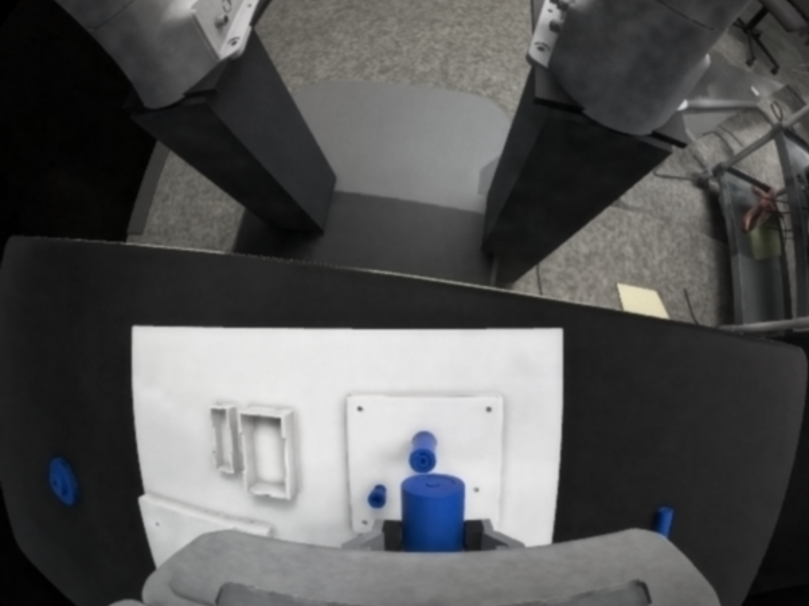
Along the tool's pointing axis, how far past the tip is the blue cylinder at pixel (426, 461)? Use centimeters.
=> 2.5 cm.
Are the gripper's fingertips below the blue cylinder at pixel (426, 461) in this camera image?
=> Yes.
